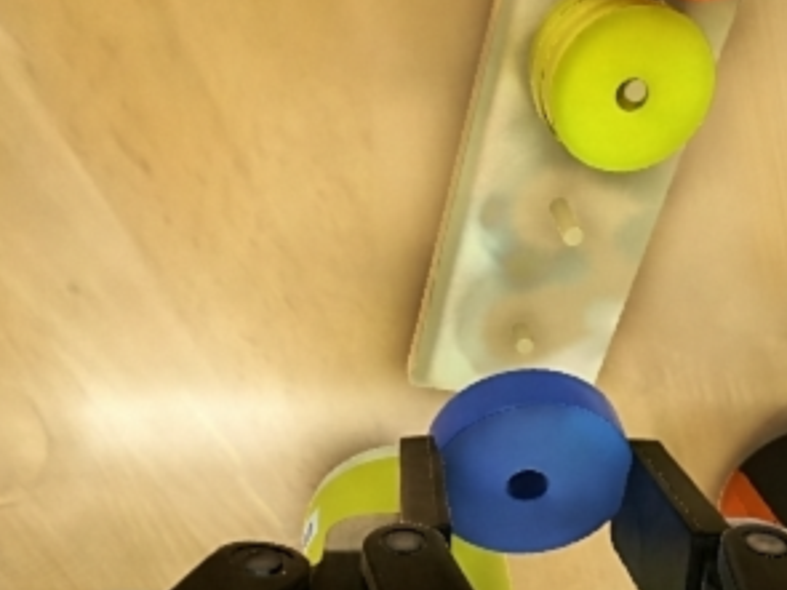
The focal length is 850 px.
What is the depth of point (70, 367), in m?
0.273
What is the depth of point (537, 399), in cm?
14.3
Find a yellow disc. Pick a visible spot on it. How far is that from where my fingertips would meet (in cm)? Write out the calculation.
Where the fingertips would meet: at (521, 488), depth ≈ 16.2 cm
Yellow disc: at (673, 118), depth ≈ 19.4 cm
Forward = object depth − fingertip depth = 19.4 − 16.2 = 3.2 cm
Right of the fingertips ≈ 3.9 cm
Down from the fingertips ≈ -7.9 cm
Straight-line distance = √(forward² + right² + down²) = √(3.2² + 3.9² + (-7.9)²) = 9.4 cm
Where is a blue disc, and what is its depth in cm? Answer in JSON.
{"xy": [500, 431], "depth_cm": 14.5}
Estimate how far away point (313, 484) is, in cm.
30.4
